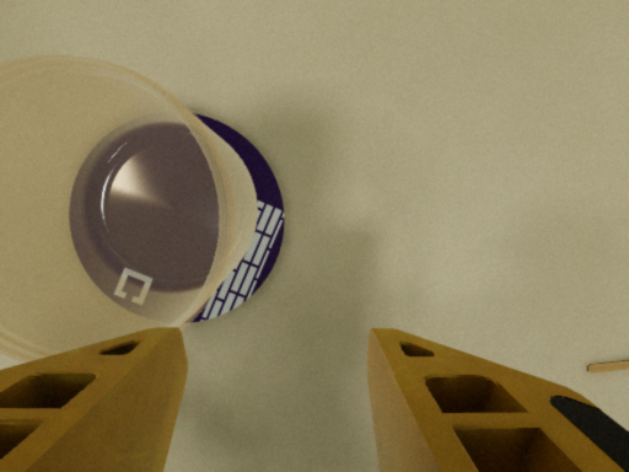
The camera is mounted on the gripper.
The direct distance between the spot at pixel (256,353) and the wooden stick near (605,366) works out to 21.5 cm.
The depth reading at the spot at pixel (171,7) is 21.5 cm.
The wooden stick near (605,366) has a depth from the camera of 24.5 cm.
